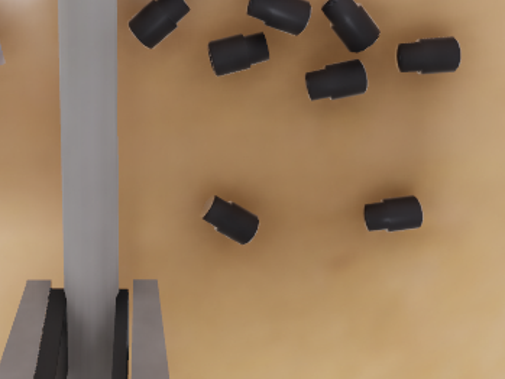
(1) Seen from the camera, which is farther off, the black end plug @ (222,57) or the grey pen @ (96,2)?
Solution: Probably the black end plug.
(2) What's the end-to-end length of the black end plug @ (222,57)?
Solution: close to 1.3 cm
(3) how far the black end plug @ (222,57) from the grey pen @ (96,2)
Solution: The distance is about 5.8 cm.
